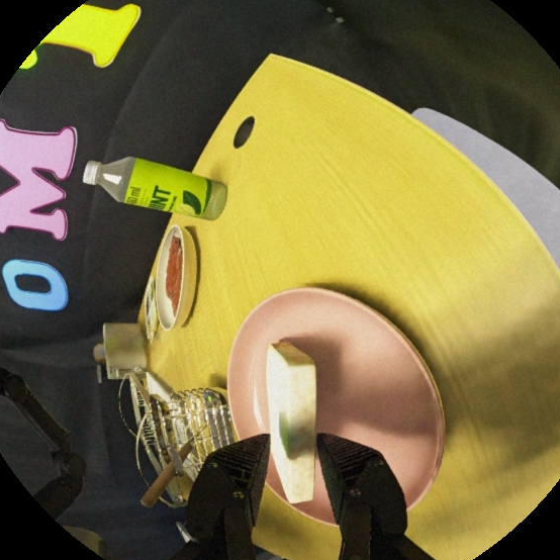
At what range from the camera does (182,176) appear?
279 millimetres

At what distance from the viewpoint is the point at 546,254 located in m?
0.067

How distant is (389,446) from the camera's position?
12.5cm

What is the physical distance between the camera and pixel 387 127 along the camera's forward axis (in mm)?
147

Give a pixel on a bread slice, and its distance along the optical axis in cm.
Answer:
[288, 454], 11.7 cm

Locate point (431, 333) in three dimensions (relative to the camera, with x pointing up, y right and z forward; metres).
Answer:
(-0.034, 0.093, 0.122)

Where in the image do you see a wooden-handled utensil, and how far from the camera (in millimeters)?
[150,498], 145 millimeters

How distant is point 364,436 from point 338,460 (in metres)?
0.069

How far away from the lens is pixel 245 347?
0.753ft

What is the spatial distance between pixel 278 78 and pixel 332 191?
0.849ft

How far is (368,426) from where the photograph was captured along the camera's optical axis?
0.141m

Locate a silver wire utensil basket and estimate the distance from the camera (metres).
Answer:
[222,439], 0.278 metres

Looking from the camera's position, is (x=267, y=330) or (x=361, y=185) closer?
(x=361, y=185)

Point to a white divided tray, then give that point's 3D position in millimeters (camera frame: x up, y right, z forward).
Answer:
(153, 301), at (-64, -363, 603)

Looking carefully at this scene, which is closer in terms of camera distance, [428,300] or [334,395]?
[428,300]

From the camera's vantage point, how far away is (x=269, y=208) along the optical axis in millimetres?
252

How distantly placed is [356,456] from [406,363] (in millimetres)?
66

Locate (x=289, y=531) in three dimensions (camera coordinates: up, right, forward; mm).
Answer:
(-337, 8, 183)

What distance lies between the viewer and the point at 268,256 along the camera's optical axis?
0.246 meters

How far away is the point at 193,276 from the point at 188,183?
0.501 ft

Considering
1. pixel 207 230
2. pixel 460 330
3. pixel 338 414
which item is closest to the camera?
pixel 460 330

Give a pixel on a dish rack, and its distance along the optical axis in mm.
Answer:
(134, 382), 542 mm

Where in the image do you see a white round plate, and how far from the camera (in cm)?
[186, 294], 36.1 cm
